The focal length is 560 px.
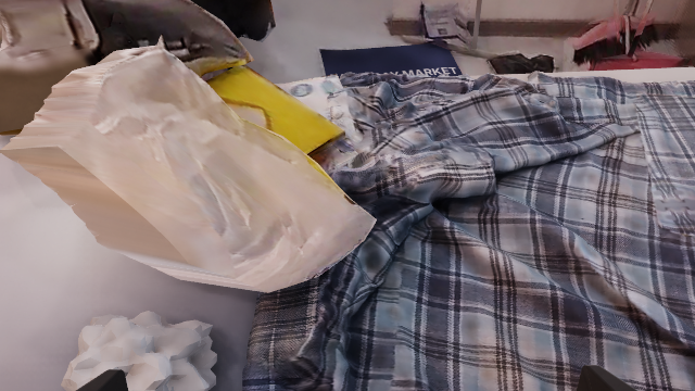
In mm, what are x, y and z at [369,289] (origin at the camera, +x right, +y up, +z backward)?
(18, -74, -442)

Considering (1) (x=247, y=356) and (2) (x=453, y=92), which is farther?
(2) (x=453, y=92)

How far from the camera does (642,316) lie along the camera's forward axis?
42.4 centimetres

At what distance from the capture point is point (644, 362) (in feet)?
1.331

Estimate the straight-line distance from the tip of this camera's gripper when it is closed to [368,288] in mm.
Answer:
331

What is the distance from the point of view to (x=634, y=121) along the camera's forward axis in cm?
59.4

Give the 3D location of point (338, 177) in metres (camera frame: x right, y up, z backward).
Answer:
(-0.008, 0.016, -0.509)

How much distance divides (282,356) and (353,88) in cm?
32.2

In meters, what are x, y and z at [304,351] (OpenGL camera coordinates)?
(-0.029, -0.104, -0.374)

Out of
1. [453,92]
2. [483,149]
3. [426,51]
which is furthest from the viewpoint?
[426,51]

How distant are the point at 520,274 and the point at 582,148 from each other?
0.597ft

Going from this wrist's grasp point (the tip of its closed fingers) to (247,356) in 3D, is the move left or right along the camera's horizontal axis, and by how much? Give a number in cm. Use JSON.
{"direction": "left", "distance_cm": 7.7}

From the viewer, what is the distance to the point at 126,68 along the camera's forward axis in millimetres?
483

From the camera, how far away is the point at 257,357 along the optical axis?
0.396 m

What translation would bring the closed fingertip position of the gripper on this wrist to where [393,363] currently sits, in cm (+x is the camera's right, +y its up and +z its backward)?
(3.3, -8.3, -29.6)

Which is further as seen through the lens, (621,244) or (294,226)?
(621,244)

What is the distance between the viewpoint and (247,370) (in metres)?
0.403

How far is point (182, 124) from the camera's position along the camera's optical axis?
472 millimetres

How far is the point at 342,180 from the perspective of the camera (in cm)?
51.8

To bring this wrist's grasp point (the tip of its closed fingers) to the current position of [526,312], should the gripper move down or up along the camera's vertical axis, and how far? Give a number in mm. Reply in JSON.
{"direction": "down", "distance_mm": 52}

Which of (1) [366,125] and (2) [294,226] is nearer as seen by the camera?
(2) [294,226]

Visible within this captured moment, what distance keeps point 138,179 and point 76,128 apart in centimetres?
6.9

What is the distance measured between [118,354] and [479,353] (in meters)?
0.252

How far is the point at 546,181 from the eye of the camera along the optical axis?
21.12 inches

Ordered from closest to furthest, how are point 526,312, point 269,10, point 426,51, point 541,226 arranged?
point 526,312, point 541,226, point 269,10, point 426,51

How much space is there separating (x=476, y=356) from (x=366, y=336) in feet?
0.270

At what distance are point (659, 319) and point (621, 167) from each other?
0.577 ft
